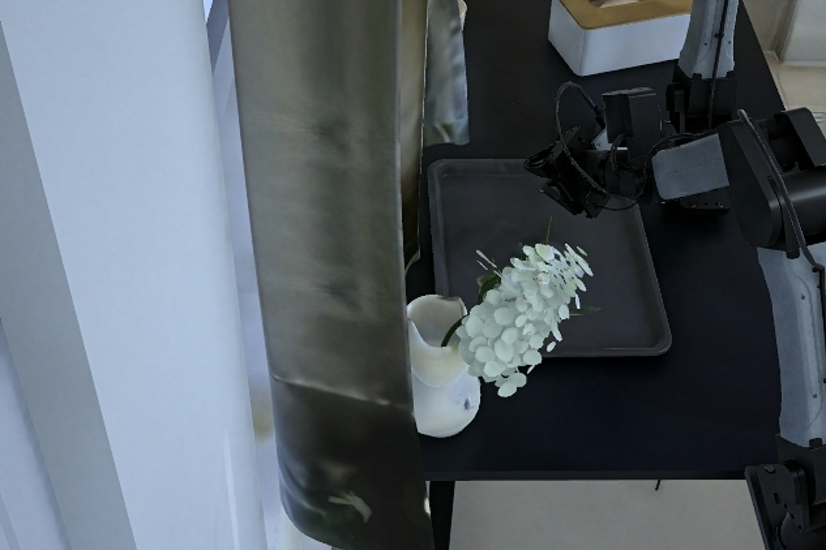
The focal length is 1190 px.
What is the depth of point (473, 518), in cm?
211.1
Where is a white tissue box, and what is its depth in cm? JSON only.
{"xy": [668, 38], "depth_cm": 186.7}
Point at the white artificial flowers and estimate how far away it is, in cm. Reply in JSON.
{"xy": [496, 351], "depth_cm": 111.9}
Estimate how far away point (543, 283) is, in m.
1.119
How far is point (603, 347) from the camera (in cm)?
144.5
